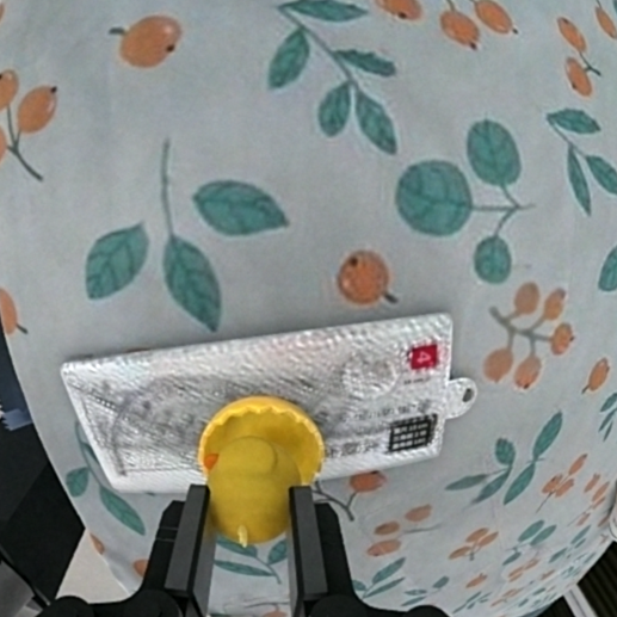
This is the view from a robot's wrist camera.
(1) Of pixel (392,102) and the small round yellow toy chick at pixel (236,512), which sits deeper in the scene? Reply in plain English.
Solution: Seen from the camera, of pixel (392,102) and the small round yellow toy chick at pixel (236,512) the further one is pixel (392,102).
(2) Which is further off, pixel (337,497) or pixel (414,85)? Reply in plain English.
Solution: Between pixel (337,497) and pixel (414,85), the object deeper in the scene is pixel (337,497).
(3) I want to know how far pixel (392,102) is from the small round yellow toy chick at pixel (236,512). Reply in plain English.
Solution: Going straight from pixel (392,102) to the small round yellow toy chick at pixel (236,512) covers 5.7 inches.
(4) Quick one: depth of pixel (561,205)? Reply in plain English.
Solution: From where the picture was taken, pixel (561,205) is about 5.2 inches away.
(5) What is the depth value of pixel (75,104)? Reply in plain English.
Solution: Pixel (75,104) lies at roughly 3.6 inches from the camera.
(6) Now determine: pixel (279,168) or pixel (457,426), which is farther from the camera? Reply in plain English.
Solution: Depth comparison of pixel (279,168) and pixel (457,426): the farther is pixel (457,426).
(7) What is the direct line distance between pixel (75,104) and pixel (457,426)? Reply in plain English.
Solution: The estimated distance from pixel (457,426) to pixel (75,104) is 8.9 inches.
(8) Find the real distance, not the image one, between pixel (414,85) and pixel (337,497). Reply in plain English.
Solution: A string stretched from pixel (414,85) to pixel (337,497) would measure 7.8 inches.
